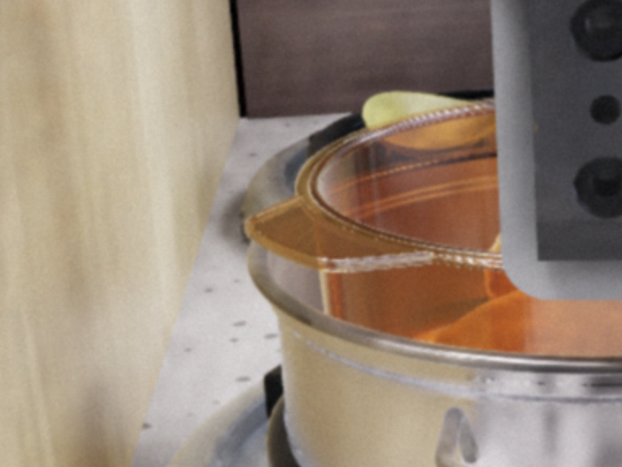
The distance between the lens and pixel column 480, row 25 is 50.1 cm.
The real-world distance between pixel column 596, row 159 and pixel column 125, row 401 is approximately 14.0 cm.
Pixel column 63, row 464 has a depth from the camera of 23.1 cm.
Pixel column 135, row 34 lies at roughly 31.6 cm from the camera.
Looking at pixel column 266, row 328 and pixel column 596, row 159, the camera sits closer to pixel column 596, row 159.
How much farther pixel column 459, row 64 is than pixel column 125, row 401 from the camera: 22.2 cm.
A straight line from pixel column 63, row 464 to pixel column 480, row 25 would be 30.0 cm long.
